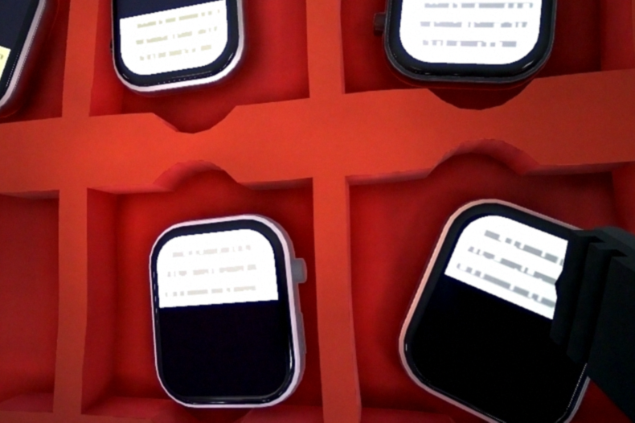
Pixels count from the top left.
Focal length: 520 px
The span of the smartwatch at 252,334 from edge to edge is 4.1 cm.
